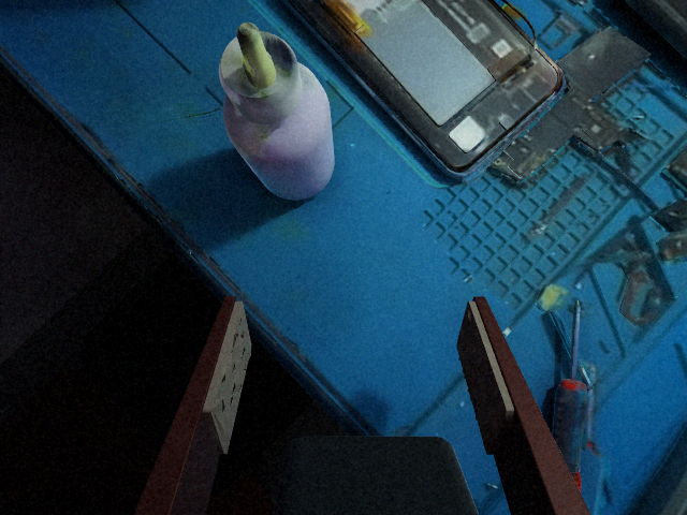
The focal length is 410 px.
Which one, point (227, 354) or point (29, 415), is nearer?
point (227, 354)

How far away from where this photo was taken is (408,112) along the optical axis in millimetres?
192

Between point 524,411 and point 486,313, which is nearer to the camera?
point 524,411

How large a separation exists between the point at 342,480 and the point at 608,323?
0.186 metres

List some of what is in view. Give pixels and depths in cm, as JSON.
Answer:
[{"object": "opened phone", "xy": [481, 65], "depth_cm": 19.2}]

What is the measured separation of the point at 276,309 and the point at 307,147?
3.33 inches

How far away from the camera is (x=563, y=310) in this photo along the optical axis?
19.0 cm

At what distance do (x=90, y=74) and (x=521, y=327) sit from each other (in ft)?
0.808

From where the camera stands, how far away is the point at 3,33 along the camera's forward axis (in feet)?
0.688

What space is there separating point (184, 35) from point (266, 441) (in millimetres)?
513

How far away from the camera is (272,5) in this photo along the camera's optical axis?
210 mm

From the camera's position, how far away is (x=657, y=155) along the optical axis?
0.199 m

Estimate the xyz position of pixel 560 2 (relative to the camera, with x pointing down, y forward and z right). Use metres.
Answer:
(-0.130, 0.208, 0.111)

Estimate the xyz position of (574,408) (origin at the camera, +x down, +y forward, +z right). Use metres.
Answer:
(0.063, 0.170, 0.097)

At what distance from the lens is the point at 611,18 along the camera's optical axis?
20.8 centimetres

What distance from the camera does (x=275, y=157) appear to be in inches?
5.30

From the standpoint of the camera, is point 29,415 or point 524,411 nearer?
point 524,411

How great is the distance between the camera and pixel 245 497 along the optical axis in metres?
0.722
